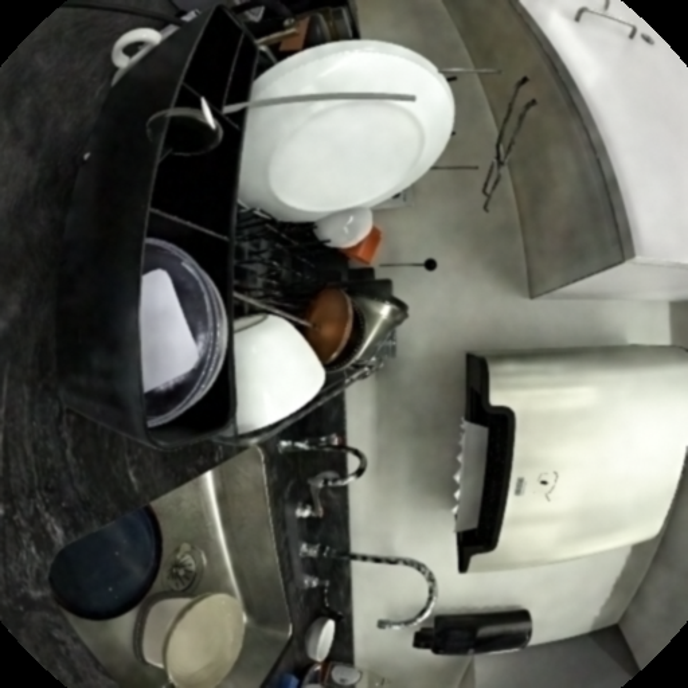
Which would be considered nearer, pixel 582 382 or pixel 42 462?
pixel 42 462

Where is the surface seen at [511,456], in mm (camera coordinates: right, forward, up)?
(201, 311, -135)

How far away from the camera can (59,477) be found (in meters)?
0.146

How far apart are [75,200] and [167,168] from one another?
0.067 m

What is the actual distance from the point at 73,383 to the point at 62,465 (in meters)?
0.109

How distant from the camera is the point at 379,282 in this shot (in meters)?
0.453

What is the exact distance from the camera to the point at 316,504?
509mm

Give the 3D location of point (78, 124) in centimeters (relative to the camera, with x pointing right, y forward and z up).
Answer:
(-23.1, 14.1, 19.1)

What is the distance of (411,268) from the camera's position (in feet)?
1.744

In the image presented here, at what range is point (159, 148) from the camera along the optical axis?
0.089 metres

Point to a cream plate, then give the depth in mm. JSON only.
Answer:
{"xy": [206, 633], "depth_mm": 326}

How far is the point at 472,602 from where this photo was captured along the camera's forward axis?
1.635ft

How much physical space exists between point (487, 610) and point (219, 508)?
0.686m

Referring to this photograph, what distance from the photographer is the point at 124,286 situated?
93 millimetres

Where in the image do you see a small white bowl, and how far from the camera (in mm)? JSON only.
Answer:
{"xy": [343, 233], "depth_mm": 334}

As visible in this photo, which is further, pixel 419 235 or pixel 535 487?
pixel 419 235

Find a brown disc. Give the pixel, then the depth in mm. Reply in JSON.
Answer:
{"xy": [320, 325], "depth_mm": 325}

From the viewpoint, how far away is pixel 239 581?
0.505 m

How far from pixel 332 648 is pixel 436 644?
37.7cm

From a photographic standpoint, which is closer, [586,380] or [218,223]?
[218,223]
